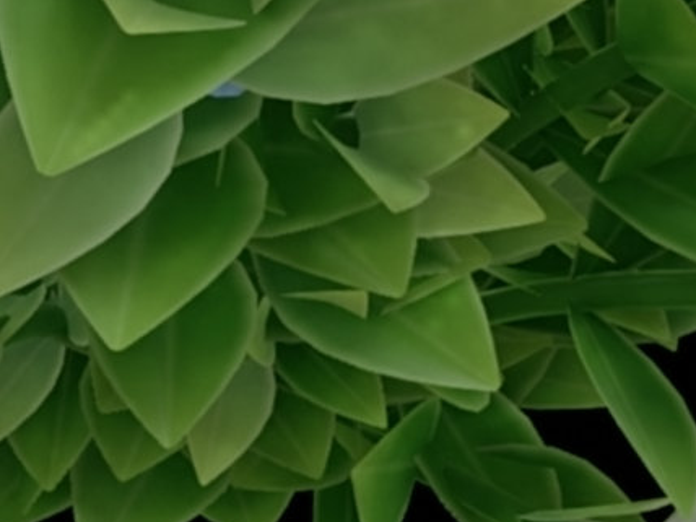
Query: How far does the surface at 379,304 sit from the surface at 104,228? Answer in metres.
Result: Approximately 0.029 meters
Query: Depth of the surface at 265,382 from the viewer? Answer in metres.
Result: Approximately 0.079 meters
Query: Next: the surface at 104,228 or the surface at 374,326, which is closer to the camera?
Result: The surface at 104,228
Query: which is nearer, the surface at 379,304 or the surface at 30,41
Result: The surface at 30,41
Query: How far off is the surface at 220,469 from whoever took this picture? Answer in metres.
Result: Approximately 0.072 meters
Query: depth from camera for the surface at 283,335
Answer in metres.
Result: Approximately 0.070 meters
